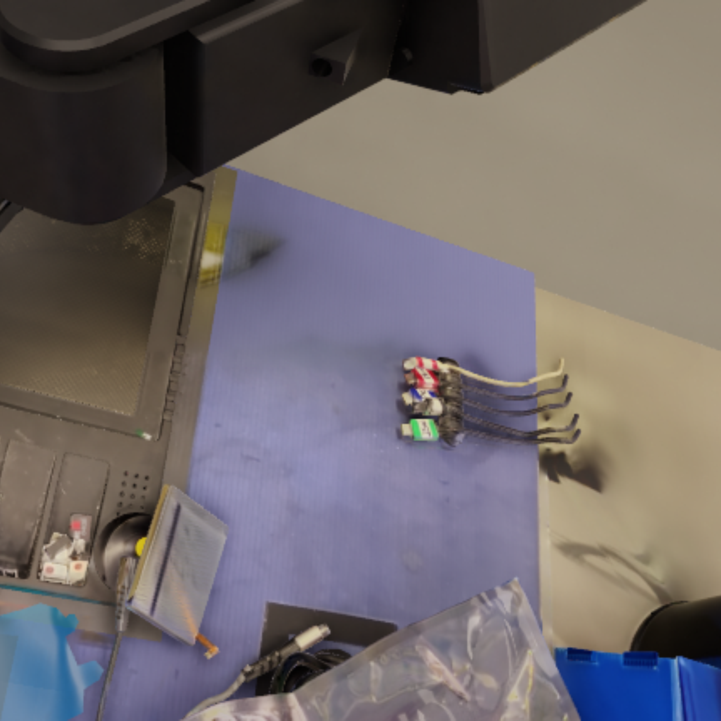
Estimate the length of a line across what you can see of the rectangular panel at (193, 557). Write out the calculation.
Actual size ≈ 6.9 cm
Opposite edges: (168, 635), (209, 512)
Size in pixels = √((209 - 168)² + (635 - 512)²) = 130 px
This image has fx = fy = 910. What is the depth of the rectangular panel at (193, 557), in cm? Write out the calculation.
Distance from the camera = focal length × actual size / size in pixels = 910 × 6.9 / 130 = 48.3 cm
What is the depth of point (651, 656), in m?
0.55
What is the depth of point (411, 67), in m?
0.37
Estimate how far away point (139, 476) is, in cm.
50.8
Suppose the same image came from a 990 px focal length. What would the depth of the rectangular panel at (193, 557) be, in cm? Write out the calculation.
Distance from the camera = focal length × actual size / size in pixels = 990 × 6.9 / 130 = 52.5 cm
